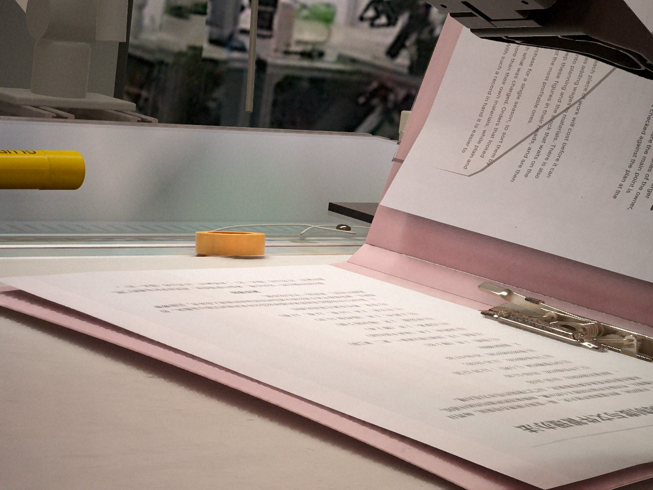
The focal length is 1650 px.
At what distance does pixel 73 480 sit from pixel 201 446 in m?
0.060

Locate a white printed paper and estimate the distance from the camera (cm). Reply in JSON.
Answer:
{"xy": [261, 332], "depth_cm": 67.7}

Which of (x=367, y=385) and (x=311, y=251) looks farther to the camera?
(x=311, y=251)

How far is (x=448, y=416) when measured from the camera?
584 millimetres

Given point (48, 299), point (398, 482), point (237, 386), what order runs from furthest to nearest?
point (48, 299), point (237, 386), point (398, 482)

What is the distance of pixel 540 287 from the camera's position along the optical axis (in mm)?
818

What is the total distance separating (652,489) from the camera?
1.829 ft

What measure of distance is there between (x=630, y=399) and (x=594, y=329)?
0.110m

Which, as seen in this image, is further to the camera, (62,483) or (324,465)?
(324,465)

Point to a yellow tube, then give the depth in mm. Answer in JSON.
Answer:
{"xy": [17, 172], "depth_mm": 1022}

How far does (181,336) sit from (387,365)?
8.2cm

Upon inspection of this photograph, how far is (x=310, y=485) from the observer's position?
1.693 feet

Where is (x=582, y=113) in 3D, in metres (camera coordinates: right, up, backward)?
(0.129, 0.066, -0.830)

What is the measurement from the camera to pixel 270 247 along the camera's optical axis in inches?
38.02

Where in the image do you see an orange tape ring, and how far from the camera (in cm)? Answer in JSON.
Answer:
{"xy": [205, 245], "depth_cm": 89.5}

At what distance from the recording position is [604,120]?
0.821m

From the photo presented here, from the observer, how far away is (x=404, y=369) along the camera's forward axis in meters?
0.647

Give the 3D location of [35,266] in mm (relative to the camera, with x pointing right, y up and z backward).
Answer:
(-142, -10, -804)

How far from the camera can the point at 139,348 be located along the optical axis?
25.03 inches

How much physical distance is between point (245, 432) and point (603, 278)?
11.29 inches
